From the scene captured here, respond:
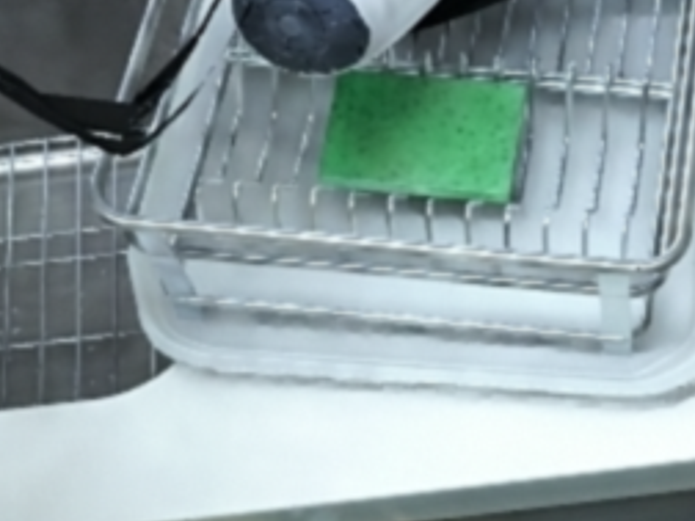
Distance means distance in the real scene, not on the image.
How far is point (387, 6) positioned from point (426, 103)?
225 mm

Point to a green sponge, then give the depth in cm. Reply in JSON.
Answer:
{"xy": [384, 133], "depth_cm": 121.1}

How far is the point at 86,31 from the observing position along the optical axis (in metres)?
1.529

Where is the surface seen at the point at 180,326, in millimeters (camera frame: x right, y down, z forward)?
(-101, 40, 1215)

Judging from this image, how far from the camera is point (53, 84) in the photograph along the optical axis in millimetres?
1570

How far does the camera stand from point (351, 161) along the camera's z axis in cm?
120.5

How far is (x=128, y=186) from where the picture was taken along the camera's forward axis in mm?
1597

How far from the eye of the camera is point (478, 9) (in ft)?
4.165

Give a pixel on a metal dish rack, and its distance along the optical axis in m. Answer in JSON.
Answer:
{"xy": [610, 299], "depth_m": 1.096}

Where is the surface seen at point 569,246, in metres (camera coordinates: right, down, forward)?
(0.137, -0.009, 1.210)

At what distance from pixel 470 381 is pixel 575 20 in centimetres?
29.5

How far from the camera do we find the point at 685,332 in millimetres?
1163

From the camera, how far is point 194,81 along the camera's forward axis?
1.327 meters

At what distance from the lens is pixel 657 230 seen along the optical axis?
46.62 inches

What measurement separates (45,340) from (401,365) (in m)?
0.439

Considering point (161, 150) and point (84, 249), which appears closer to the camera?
point (161, 150)
